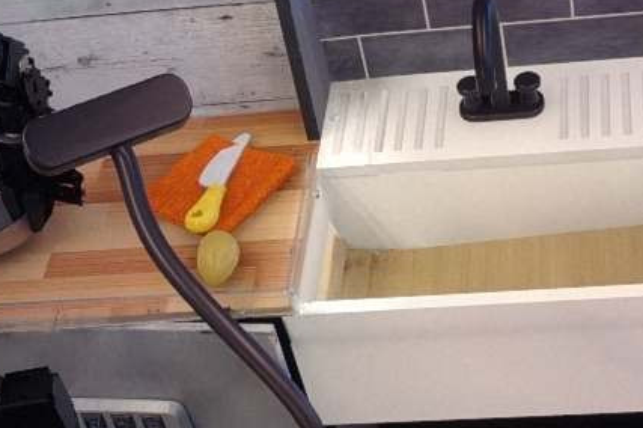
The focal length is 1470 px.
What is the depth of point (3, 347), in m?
1.226
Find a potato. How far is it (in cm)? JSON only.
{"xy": [225, 256], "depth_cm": 116.8}
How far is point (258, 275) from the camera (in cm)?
118.6
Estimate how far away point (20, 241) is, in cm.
122.3
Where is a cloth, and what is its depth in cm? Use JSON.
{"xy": [270, 172], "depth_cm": 125.4}
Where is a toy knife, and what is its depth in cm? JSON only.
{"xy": [216, 181], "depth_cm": 125.6}
